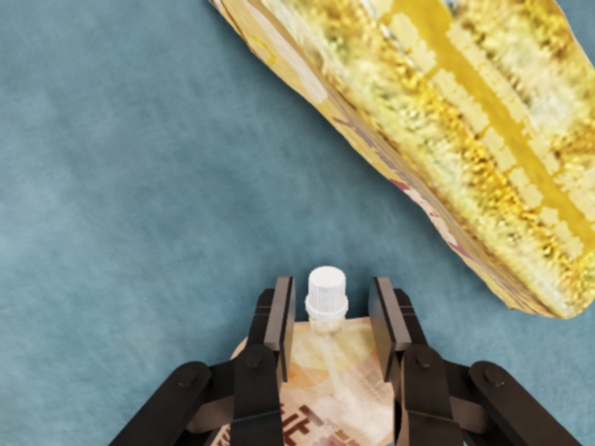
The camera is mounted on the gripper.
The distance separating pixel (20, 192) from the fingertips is 0.147 m.
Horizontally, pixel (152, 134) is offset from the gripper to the left.
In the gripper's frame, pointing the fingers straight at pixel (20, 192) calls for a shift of 0.139 m to the left and 0.040 m up.
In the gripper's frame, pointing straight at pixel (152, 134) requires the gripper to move up.
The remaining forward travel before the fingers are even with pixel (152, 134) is 0.034 m.
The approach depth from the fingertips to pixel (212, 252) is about 0.021 m.
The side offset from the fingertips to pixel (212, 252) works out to 0.057 m to the left.
